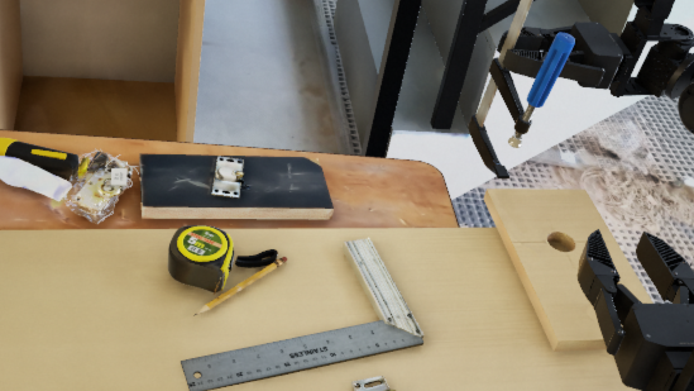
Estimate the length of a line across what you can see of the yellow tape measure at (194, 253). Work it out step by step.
Actual span: about 7.3 cm
Opposite edges: (169, 245), (232, 266)
Apparent span = sqrt((232 - 169)^2 + (266 - 245)^2) = 66 px
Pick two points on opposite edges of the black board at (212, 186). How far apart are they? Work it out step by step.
Actual span: about 23.5 cm
Opposite edges: (140, 186), (327, 186)
Apparent span = 327 - 140 = 187 px
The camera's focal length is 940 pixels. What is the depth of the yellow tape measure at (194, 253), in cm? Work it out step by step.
Depth = focal length * actual span / apparent span = 940 * 7.3 / 66 = 104.0 cm
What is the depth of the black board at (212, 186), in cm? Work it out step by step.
Depth = focal length * actual span / apparent span = 940 * 23.5 / 187 = 118.1 cm
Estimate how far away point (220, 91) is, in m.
2.706
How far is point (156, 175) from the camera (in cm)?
116.5
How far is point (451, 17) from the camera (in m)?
2.487
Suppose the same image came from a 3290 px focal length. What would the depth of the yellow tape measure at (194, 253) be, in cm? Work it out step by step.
Depth = focal length * actual span / apparent span = 3290 * 7.3 / 66 = 363.9 cm
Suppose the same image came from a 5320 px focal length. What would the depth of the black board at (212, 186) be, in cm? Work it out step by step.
Depth = focal length * actual span / apparent span = 5320 * 23.5 / 187 = 668.6 cm
